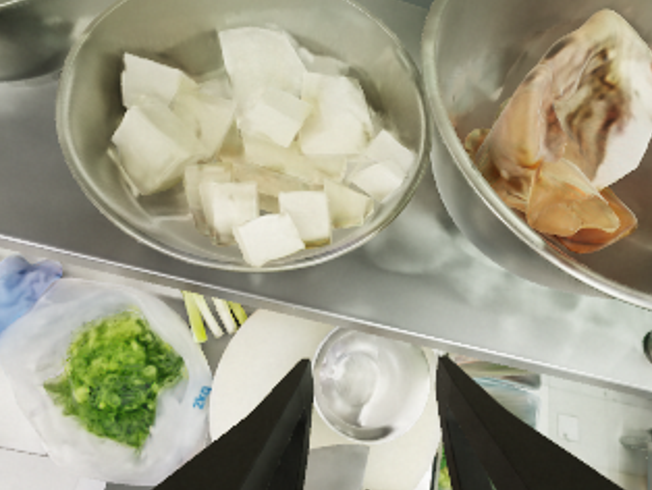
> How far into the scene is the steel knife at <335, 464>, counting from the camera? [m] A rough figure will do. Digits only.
0.48
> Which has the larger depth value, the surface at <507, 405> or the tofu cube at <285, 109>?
surface at <507, 405>
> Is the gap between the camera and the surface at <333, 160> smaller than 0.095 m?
No.
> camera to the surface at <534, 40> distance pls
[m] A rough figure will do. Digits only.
0.25
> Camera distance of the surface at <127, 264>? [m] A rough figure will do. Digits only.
0.22
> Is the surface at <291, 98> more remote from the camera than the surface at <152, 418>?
No.
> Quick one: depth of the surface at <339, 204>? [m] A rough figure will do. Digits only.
0.18
